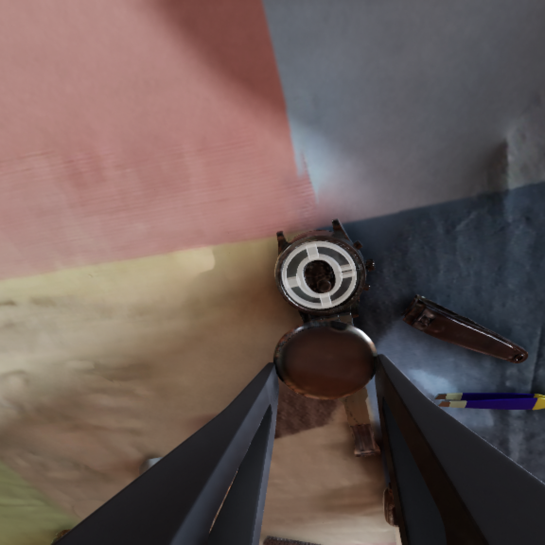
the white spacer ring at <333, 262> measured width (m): 0.036
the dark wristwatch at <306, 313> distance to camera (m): 0.152
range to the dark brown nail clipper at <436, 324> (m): 0.148
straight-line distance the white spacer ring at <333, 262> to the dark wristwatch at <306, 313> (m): 0.034
